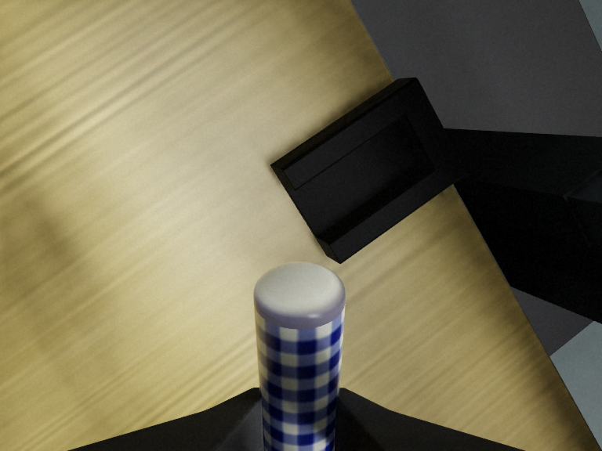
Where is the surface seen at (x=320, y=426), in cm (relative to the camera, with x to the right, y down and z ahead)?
(0.4, 3.6, 12.8)

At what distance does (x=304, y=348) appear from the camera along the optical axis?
11.6cm

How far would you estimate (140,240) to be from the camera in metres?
0.32

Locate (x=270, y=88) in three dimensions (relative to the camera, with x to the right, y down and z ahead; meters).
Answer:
(-0.014, -0.063, 0.329)

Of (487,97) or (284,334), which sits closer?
(284,334)

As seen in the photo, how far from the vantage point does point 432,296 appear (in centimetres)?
37.2

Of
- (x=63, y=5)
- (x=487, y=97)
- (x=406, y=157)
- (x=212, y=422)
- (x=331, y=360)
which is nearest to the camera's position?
(x=212, y=422)

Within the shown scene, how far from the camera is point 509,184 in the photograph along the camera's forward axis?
2.060 ft

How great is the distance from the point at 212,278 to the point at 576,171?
14.36 inches

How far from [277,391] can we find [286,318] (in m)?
0.02

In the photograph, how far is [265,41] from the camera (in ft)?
1.07

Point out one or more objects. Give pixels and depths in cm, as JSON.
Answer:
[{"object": "spoon", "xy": [300, 292], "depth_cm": 11.5}]

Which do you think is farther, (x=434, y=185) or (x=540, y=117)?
(x=540, y=117)

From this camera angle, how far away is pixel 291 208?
13.44 inches

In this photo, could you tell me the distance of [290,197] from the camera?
0.34 meters

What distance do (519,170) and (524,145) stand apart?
0.06m

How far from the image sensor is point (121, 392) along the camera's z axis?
13.04 inches

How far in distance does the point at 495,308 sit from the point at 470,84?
0.58 metres
